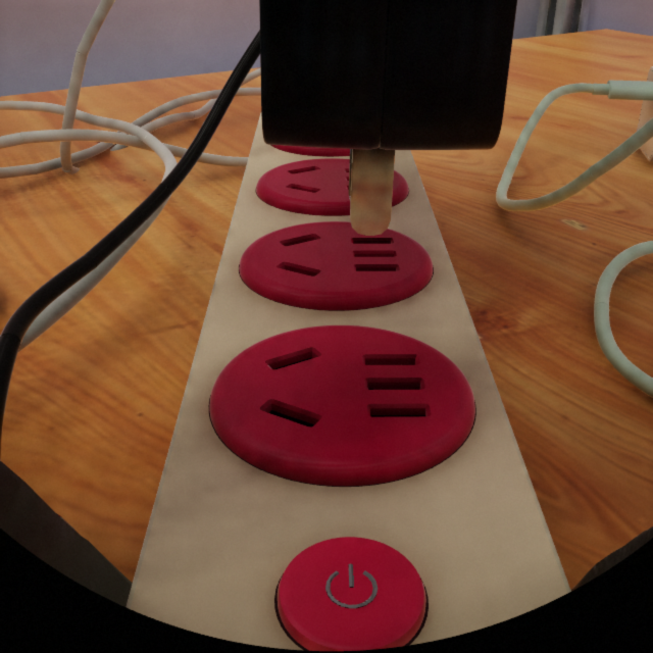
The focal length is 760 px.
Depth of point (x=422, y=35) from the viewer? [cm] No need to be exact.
9 cm
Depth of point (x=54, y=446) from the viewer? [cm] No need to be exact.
15 cm
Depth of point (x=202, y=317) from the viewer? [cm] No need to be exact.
19 cm
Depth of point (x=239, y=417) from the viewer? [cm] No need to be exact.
10 cm
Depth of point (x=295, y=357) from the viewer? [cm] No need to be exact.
11 cm
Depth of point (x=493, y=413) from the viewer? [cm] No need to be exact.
10 cm
